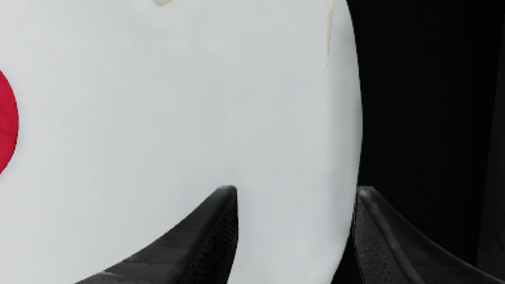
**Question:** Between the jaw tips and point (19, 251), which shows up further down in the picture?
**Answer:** point (19, 251)

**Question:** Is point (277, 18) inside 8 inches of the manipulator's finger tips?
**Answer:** yes

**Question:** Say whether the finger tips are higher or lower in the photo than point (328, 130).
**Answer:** lower

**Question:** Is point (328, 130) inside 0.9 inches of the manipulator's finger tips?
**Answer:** no

